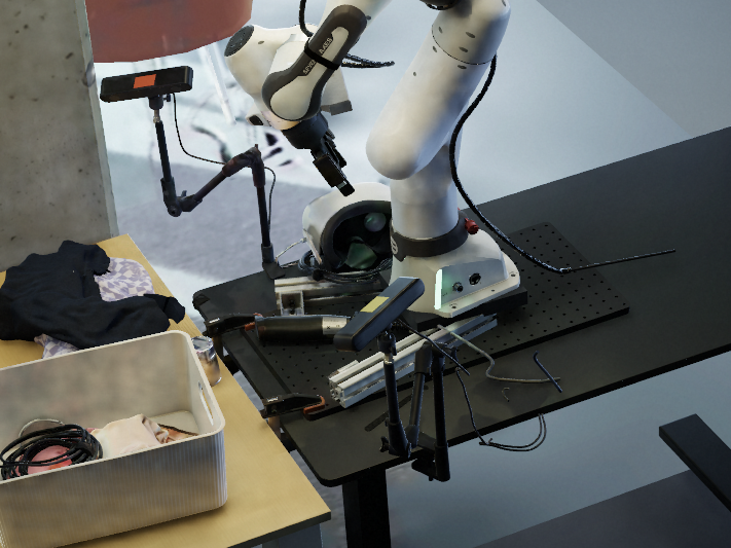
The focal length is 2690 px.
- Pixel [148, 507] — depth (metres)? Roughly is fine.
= 4.2
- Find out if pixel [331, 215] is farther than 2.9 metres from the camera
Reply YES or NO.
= YES
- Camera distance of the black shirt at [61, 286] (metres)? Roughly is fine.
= 4.6
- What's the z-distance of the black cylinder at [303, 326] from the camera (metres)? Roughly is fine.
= 4.6
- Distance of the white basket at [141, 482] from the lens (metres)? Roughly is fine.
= 4.2
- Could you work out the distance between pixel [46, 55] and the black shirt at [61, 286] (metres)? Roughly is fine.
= 0.4
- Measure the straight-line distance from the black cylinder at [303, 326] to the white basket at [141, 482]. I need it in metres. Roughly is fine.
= 0.5
